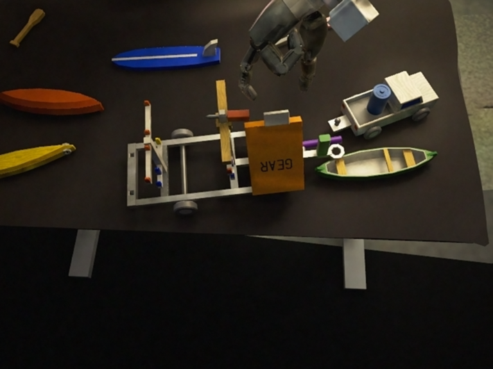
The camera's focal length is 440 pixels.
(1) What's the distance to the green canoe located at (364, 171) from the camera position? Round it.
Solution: approx. 85cm
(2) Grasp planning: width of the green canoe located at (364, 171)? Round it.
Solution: approx. 6cm
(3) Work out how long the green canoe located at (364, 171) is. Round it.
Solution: approx. 23cm
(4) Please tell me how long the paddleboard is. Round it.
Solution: approx. 24cm
